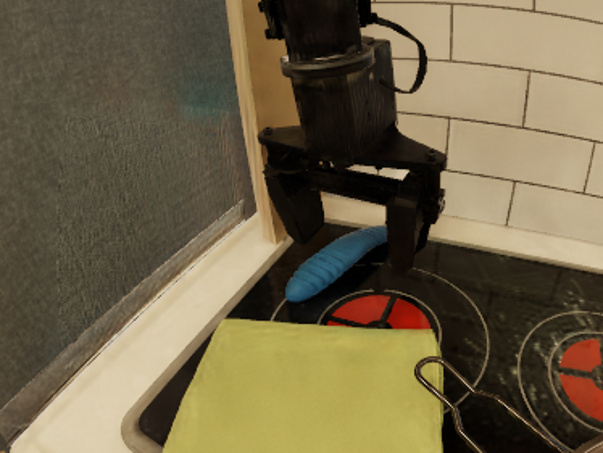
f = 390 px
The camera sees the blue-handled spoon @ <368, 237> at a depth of 22.2 centimeters.
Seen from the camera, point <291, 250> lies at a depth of 24.3 centimeters.
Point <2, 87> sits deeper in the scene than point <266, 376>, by 7.5 centimeters.
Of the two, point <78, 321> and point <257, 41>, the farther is point <78, 321>.
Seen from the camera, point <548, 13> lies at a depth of 16.9 centimeters.
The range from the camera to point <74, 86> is 28.8 centimeters.
